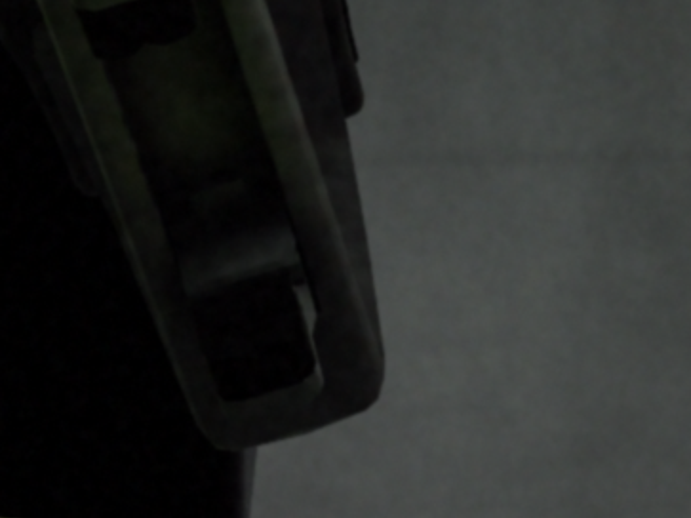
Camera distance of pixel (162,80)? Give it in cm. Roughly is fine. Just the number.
51
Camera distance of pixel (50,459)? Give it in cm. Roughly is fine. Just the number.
91
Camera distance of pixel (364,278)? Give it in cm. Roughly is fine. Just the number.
58
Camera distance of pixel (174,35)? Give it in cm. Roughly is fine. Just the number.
44
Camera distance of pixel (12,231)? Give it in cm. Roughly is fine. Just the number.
86
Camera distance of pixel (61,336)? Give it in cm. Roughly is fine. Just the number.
88
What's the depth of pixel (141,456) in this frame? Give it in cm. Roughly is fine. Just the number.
91
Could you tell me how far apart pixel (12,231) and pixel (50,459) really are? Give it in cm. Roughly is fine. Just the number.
9
